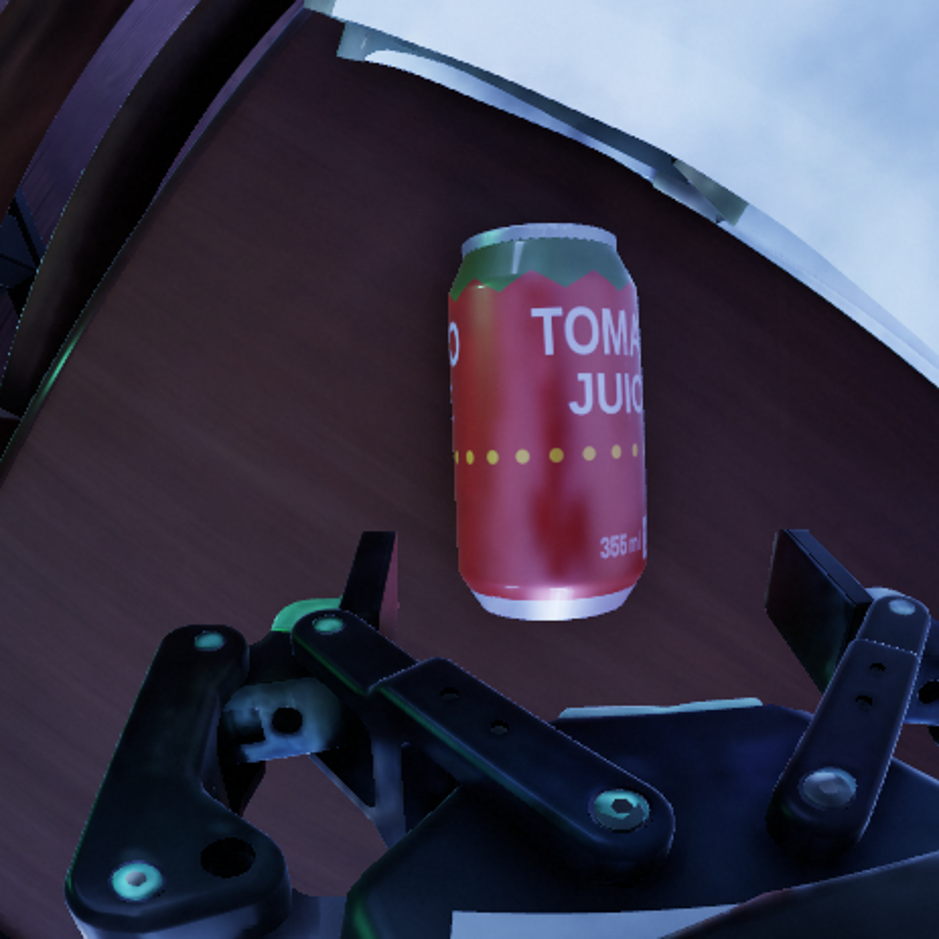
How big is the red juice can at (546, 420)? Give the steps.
Actual size ≈ 12.5 cm
Endpoints: (539, 223), (555, 620)
Size in pixels = sqrt((555 - 539)^2 + (620 - 223)^2) = 397 px
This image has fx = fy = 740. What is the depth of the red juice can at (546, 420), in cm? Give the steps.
Depth = focal length * actual size / size in pixels = 740 * 12.5 / 397 = 23.3 cm
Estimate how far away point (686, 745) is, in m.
0.087
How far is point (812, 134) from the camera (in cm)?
21.7
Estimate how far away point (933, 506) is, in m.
0.297
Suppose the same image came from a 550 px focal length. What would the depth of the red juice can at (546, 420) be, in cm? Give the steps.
Depth = focal length * actual size / size in pixels = 550 * 12.5 / 397 = 17.3 cm
